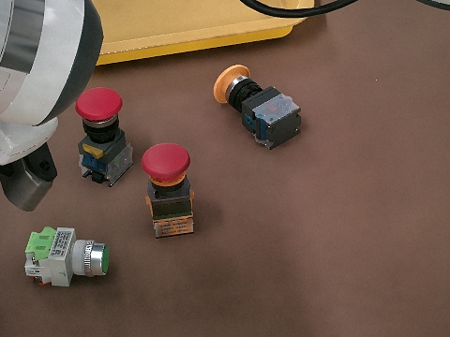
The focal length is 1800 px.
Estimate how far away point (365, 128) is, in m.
1.549
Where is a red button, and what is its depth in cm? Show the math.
Location: (172, 184)
Edges: (147, 192), (190, 187)
Apparent span = √((190 − 147)² + (192 − 187)²) = 43 px
Real span ≈ 3.5 cm
Depth = focal length × real span / apparent span = 1800 × 3.5 / 43 = 146.5 cm
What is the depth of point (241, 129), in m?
1.557
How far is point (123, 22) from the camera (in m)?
1.675
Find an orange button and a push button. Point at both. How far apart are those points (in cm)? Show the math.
Orange button: at (237, 86), depth ≈ 155.0 cm
Push button: at (66, 257), depth ≈ 140.9 cm
Difference across the image ≈ 19.3 cm
Depth difference = 155.0 − 140.9 = 14.1 cm
Total distance = √(difference across the image² + depth difference²) = √(19.3² + 14.1²) = 23.9 cm
